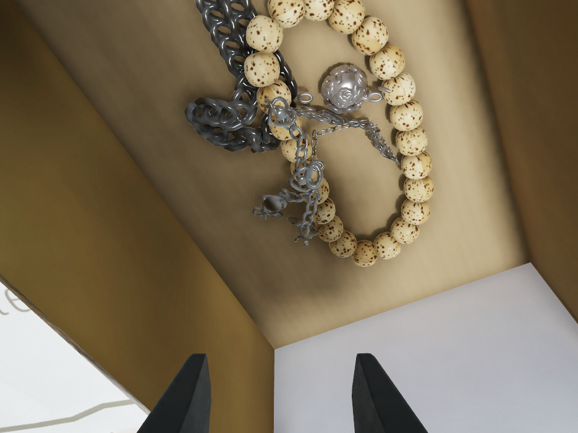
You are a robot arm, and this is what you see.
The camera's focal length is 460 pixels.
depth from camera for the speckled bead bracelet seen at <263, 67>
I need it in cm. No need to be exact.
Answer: 12 centimeters
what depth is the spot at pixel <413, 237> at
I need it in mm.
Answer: 162 millimeters
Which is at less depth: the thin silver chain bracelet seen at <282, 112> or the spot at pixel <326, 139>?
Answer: The thin silver chain bracelet seen at <282, 112>
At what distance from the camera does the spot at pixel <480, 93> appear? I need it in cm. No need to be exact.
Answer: 14 centimeters
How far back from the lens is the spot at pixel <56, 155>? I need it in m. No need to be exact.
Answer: 0.12 meters
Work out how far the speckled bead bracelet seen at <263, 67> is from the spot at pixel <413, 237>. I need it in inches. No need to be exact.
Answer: 3 inches
